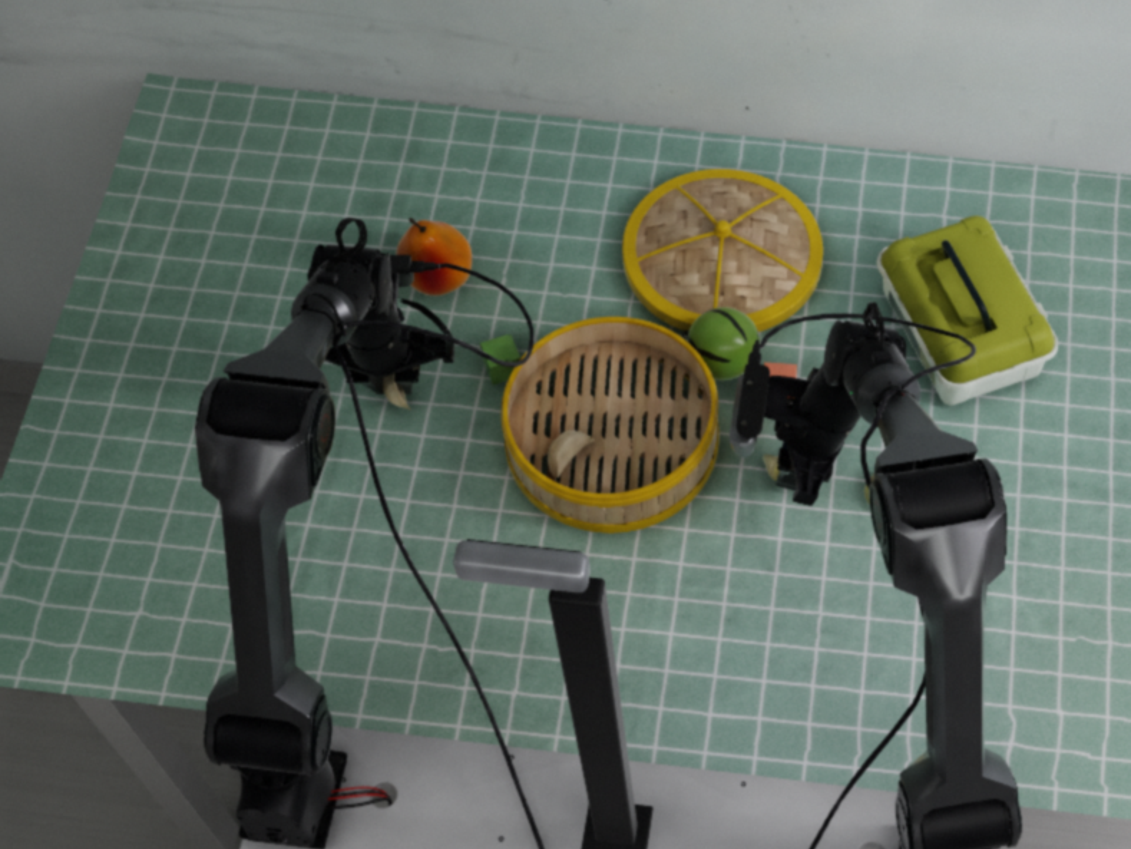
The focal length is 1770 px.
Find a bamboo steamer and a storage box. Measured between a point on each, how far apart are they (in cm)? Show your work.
Bamboo steamer: pixel (670, 346), depth ≈ 183.8 cm
Storage box: pixel (964, 291), depth ≈ 182.3 cm
Offset across the image ≈ 30.7 cm
Depth offset = 183.8 - 182.3 = 1.5 cm
Total distance = sqrt(offset across the image^2 + depth offset^2) = sqrt(30.7^2 + 1.5^2) = 30.7 cm
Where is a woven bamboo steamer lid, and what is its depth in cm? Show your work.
Location: (731, 258)
Edge pixels: (622, 248), (822, 252)
Apparent size = sqrt((822 - 622)^2 + (252 - 248)^2) = 200 px
Real size ≈ 21.8 cm
Distance from the camera = focal length * real size / apparent size = 1770 * 21.8 / 200 = 192.9 cm
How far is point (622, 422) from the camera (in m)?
1.811
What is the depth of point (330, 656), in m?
1.715
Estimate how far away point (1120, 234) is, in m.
1.961
